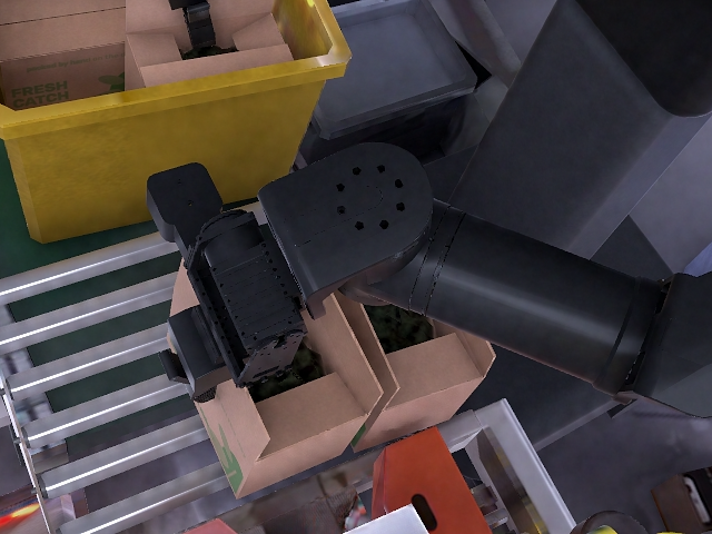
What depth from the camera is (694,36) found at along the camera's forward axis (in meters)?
0.851

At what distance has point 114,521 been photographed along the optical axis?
0.918 m

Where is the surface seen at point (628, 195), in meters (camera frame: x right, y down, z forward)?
(0.312, -0.082, 1.126)

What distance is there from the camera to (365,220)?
0.591m

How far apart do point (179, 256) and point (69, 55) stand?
11.21 inches

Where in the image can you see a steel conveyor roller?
(104,357)

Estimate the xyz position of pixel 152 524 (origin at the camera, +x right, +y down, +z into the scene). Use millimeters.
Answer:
(-305, 387, 1468)

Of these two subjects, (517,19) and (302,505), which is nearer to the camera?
(302,505)

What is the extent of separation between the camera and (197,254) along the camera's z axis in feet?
2.285

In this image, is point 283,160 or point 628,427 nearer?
point 283,160

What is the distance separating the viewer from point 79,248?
122.4cm

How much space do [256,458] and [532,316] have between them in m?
0.302

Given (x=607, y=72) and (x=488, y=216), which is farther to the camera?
(x=488, y=216)

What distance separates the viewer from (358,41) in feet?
5.734

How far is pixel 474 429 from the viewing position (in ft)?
3.420

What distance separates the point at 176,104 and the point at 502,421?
1.586 ft

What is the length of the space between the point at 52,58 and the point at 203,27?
0.227 m

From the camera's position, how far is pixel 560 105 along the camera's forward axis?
1.058 meters
